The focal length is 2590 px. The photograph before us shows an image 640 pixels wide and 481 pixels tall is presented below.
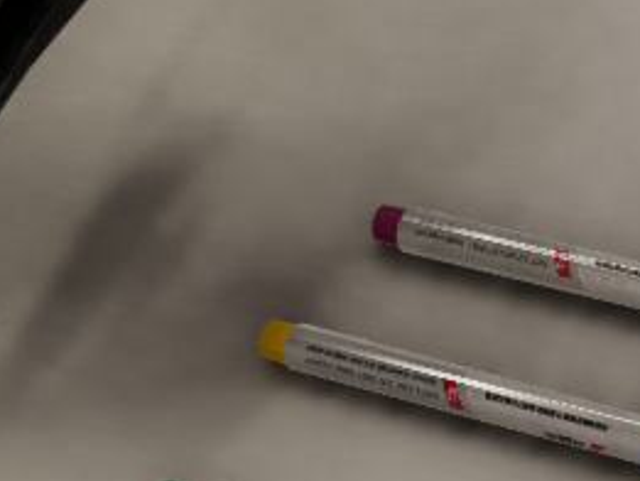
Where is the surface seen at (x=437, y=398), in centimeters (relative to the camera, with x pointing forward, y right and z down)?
(57.1, 2.6, 3.5)

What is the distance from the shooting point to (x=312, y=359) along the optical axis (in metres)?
0.587

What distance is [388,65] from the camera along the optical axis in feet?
2.173

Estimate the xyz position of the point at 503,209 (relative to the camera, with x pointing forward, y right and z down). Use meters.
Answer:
(0.617, 0.044, -0.007)

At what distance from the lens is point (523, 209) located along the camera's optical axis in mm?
615

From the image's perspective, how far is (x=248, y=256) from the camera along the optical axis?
0.627 meters

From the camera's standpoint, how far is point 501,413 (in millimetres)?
563

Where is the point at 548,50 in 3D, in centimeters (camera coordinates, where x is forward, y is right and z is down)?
(65.2, 5.7, -4.8)

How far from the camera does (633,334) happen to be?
1.901ft

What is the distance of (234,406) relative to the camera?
59.5 cm

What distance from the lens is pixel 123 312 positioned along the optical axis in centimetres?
62.5

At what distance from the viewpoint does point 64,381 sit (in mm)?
614
